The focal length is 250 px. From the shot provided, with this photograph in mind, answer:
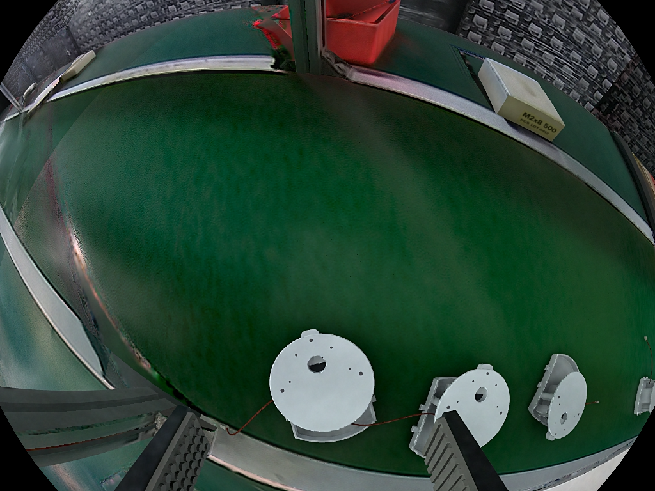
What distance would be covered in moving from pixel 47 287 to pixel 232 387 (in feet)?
1.01

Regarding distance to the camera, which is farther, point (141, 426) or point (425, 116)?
point (425, 116)

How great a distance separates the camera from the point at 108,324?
173 millimetres

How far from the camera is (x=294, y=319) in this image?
0.598 ft

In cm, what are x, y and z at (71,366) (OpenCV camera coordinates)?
(-28.7, 13.6, 15.2)

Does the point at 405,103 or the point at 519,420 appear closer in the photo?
the point at 519,420

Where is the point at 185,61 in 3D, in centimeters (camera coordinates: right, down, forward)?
(-26.8, -34.6, 33.0)

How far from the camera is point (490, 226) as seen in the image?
8.36 inches

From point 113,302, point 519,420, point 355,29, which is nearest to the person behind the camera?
point 519,420

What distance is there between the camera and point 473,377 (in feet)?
0.45

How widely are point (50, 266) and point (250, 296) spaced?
1.039 ft

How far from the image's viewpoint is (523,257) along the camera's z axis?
201mm

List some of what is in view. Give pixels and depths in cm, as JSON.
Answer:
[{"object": "cream rectangular block", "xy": [522, 109], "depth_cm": 25.1}, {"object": "white plastic housing", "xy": [328, 396], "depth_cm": 13.6}]

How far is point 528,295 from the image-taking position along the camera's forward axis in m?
0.19

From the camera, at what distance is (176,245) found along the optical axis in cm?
20.3

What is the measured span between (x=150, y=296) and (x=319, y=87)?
0.31 metres

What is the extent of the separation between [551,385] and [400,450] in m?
0.17

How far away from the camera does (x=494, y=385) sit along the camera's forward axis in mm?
134
